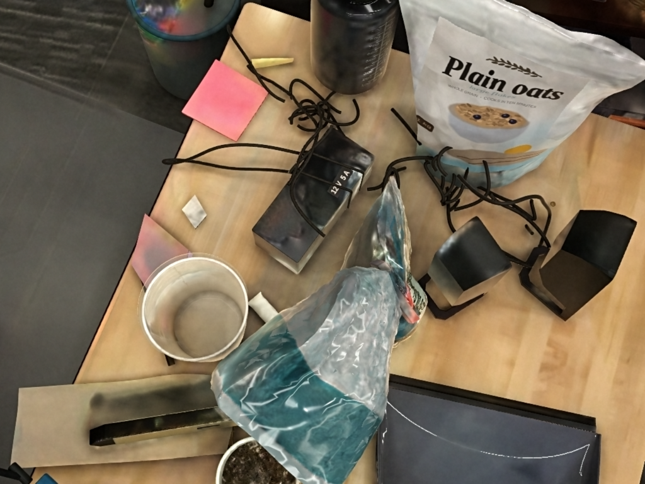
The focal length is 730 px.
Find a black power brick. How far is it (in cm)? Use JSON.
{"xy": [332, 188], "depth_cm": 78.1}
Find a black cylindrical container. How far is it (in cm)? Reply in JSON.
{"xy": [361, 30], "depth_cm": 72.5}
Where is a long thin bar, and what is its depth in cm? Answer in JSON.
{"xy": [113, 435], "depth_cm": 72.8}
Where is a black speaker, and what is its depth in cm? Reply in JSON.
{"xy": [471, 244], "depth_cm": 65.7}
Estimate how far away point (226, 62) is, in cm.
88.0
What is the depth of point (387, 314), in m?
0.668
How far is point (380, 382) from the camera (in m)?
0.642
